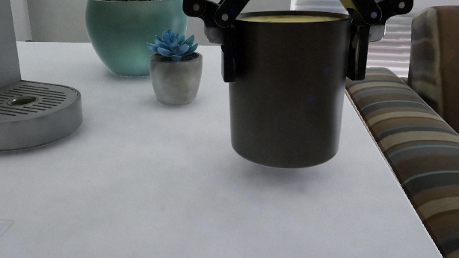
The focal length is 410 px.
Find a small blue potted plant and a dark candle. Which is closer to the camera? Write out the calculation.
Small blue potted plant: pixel (170, 82), depth ≈ 44.7 cm
Dark candle: pixel (278, 49), depth ≈ 26.0 cm
Compare the depths: 26.0 < 44.7
Answer: dark candle
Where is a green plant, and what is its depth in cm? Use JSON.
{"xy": [114, 45], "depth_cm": 53.3}
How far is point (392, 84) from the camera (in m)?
0.684
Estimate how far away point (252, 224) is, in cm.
26.1
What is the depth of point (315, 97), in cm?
27.0
